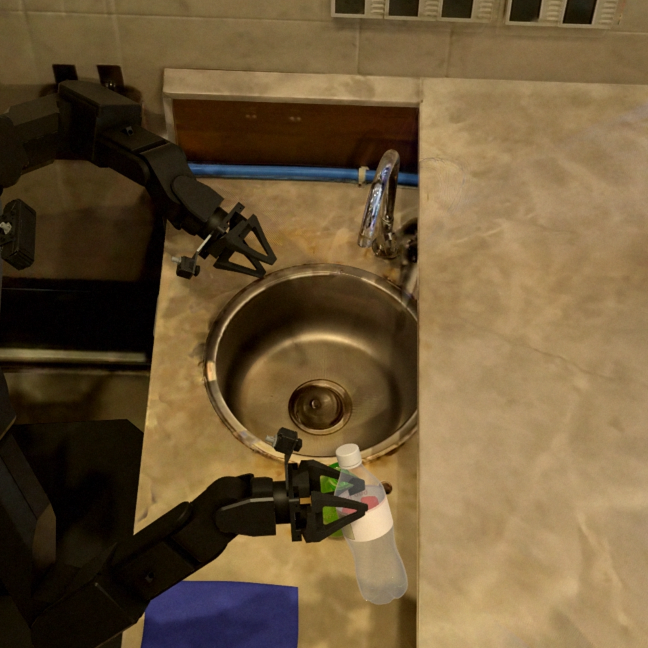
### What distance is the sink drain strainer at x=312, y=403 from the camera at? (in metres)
2.65

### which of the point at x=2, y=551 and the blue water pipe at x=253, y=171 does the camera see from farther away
blue water pipe at x=253, y=171

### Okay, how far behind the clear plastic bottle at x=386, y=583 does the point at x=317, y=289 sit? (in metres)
0.66

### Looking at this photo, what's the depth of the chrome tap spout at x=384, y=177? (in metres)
2.32

